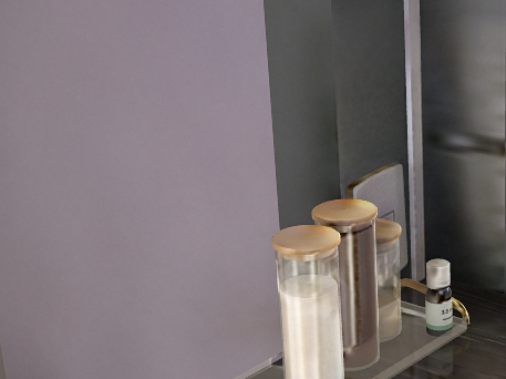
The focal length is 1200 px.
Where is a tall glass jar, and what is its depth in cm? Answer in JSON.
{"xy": [315, 288], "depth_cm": 104.8}
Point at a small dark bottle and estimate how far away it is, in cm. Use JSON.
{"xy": [434, 319], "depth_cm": 120.0}
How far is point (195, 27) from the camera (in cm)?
128.8
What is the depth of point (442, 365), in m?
1.156
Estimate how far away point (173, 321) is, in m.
1.481
